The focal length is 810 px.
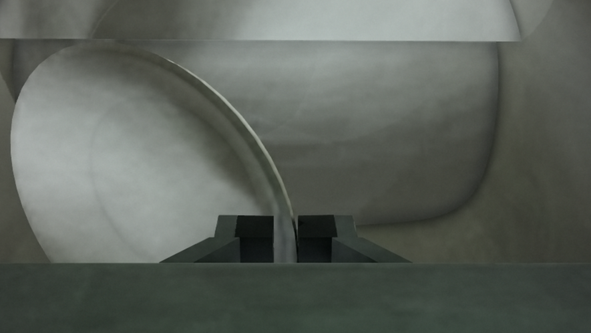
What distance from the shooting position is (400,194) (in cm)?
36.9

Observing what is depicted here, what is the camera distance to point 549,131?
0.31m

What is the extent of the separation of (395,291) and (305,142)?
0.692 ft

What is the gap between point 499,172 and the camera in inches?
13.86

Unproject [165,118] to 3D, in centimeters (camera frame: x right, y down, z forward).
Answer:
(-3.9, -1.4, 24.4)

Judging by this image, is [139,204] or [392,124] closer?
[139,204]

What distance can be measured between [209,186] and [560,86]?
136 mm

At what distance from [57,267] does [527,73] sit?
21.9 cm

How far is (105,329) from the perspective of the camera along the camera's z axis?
0.457 feet

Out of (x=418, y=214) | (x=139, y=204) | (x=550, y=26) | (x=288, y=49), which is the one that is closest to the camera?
(x=139, y=204)

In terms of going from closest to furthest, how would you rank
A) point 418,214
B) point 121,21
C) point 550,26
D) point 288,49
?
point 550,26
point 121,21
point 288,49
point 418,214

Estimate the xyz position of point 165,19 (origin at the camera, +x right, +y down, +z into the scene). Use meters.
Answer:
(-0.050, -0.057, 0.311)

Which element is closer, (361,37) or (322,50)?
(361,37)

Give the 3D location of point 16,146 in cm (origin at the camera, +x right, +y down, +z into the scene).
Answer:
(-9.4, -0.7, 27.0)

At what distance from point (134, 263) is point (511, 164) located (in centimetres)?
21.7

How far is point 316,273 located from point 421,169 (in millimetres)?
215

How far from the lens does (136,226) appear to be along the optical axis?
0.27 m

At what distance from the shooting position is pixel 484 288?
153 mm

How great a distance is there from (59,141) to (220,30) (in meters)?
0.08

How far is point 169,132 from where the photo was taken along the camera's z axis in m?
0.24

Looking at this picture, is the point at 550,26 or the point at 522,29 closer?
the point at 550,26

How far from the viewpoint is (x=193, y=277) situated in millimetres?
157

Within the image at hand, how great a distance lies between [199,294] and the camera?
15.1 cm
